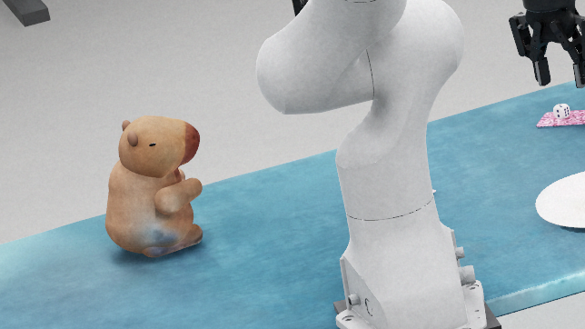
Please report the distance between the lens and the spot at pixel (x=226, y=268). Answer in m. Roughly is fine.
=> approximately 4.1 m
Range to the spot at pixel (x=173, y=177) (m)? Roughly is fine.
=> approximately 4.2 m
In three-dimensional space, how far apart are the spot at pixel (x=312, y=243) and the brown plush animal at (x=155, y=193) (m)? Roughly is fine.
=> approximately 0.2 m
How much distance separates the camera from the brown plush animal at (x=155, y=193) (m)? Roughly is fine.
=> approximately 4.2 m
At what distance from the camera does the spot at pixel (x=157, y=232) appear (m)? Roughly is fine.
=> approximately 4.2 m
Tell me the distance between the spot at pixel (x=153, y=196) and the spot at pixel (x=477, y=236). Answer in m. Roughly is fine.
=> approximately 0.4 m
